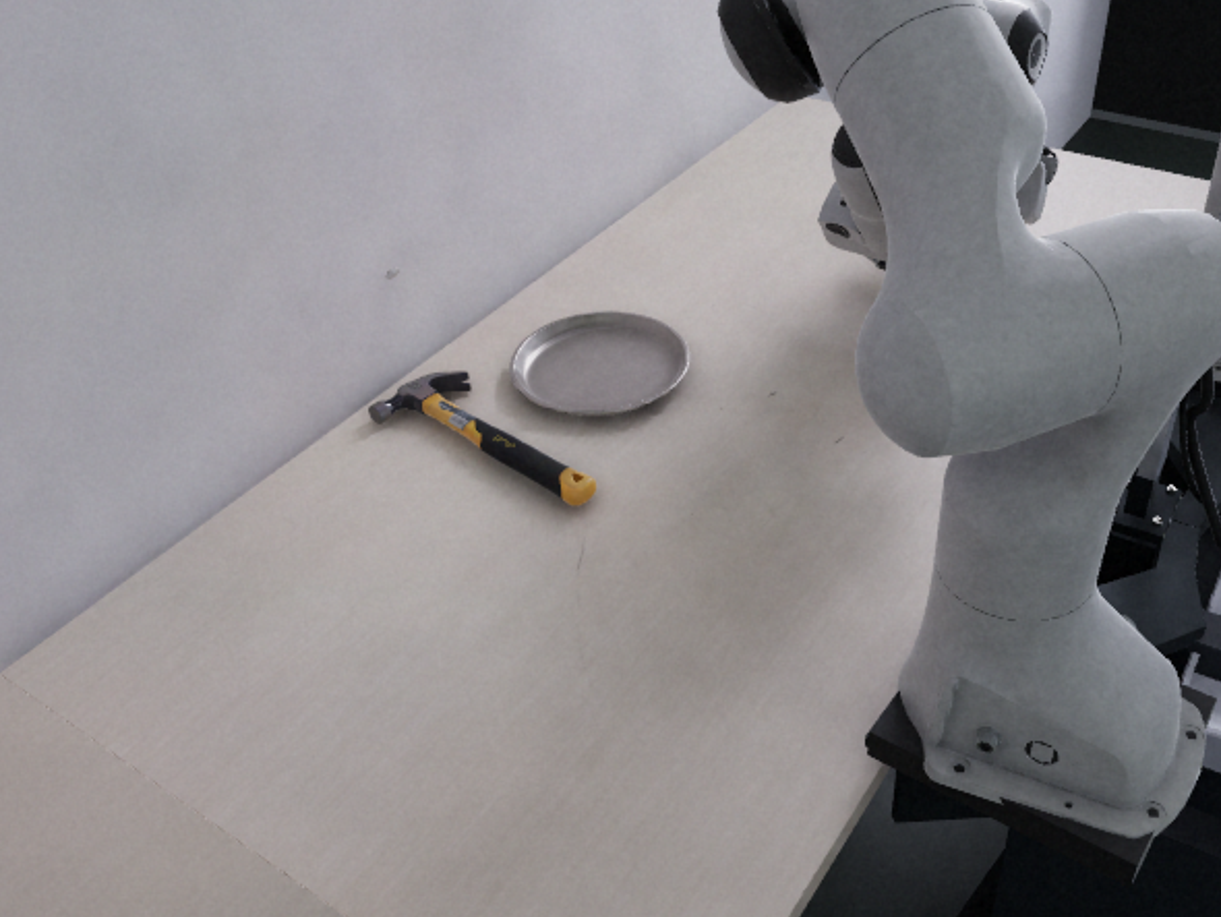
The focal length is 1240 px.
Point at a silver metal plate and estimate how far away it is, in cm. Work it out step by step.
Pixel: (545, 371)
Opposite edges: (509, 363), (689, 363)
Apparent span = 689 - 509 = 180 px
Physical span ≈ 20.3 cm
Distance = focal length · physical span / apparent span = 1240 · 20.3 / 180 = 139.8 cm
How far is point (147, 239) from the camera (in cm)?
106.7
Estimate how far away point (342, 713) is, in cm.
102.8
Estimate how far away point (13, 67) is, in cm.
92.2
